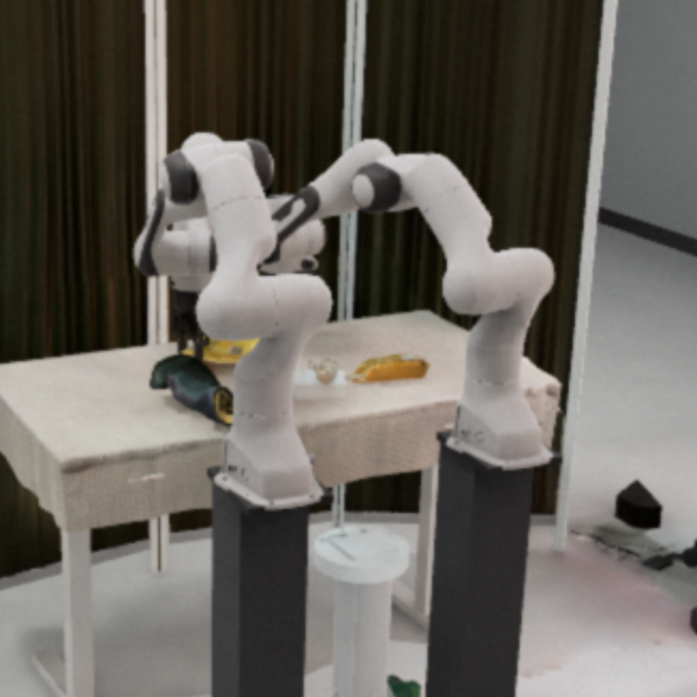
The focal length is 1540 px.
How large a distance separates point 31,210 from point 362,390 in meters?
0.877

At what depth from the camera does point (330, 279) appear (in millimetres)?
4057

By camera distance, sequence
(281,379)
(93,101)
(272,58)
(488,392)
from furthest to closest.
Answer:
(272,58), (93,101), (488,392), (281,379)

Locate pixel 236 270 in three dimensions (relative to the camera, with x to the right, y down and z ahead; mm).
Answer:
(-200, -139, 2754)

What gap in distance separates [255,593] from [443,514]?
481 mm

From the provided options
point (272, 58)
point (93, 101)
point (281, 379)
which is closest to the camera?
point (281, 379)

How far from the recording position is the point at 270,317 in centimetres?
275.2

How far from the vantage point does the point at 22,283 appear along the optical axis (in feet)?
11.767

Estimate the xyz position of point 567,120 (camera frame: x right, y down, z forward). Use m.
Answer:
(0.559, -0.581, 3.979)

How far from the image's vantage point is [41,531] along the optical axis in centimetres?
383.0

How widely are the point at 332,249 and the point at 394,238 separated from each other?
16.4 cm

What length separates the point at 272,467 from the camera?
278.0cm

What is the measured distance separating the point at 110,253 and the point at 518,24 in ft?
3.822

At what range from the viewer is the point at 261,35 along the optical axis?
12.420 feet

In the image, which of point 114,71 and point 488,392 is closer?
point 488,392

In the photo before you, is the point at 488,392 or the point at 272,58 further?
the point at 272,58

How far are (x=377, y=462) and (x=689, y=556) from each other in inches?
52.22

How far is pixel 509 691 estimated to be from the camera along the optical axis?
128.59 inches

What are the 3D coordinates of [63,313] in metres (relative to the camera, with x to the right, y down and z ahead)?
(-0.684, -0.085, 3.690)

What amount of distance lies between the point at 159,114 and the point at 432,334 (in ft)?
2.795

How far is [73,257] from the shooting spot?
3.667m

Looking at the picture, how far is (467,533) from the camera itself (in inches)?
122.07
